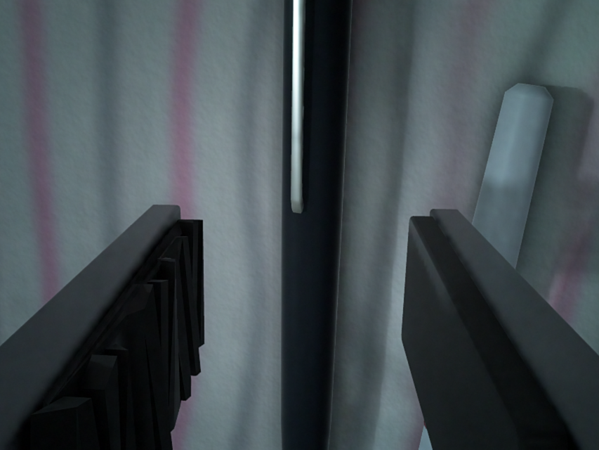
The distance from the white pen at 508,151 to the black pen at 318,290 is 5 centimetres.
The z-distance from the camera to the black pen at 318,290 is 12 centimetres.
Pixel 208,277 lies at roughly 14 centimetres from the camera.
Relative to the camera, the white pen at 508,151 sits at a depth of 12 centimetres.
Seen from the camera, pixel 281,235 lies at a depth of 12 centimetres.
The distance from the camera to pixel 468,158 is 13 centimetres.
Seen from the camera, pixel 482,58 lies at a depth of 12 centimetres.
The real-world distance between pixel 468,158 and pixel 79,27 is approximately 8 centimetres.
